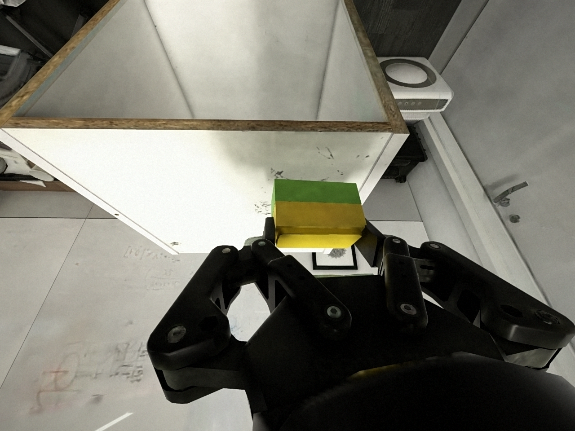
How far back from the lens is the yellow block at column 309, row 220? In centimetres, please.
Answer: about 13.9 centimetres
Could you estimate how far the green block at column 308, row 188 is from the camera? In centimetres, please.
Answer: about 15.2 centimetres
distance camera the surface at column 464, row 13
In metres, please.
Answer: about 1.151 metres
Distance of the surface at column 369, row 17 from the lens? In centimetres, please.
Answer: about 116.6 centimetres
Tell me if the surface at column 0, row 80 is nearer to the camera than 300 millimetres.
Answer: no
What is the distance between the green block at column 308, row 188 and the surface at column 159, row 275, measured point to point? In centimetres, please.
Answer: about 128.9 centimetres
